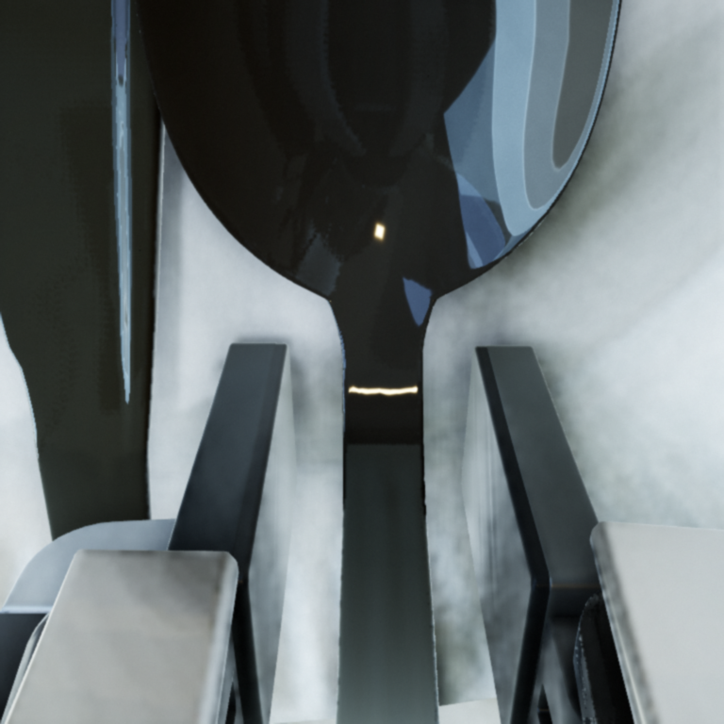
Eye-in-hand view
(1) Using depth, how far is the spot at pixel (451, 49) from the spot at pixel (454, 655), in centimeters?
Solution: 8.4 cm
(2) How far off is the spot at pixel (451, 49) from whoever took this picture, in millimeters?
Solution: 67 mm
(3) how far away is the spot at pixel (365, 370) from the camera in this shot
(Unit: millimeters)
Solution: 77 mm
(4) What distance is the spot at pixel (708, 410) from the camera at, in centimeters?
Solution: 9.1 cm
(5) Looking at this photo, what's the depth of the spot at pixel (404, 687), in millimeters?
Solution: 106 mm
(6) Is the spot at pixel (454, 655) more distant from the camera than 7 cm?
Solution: Yes
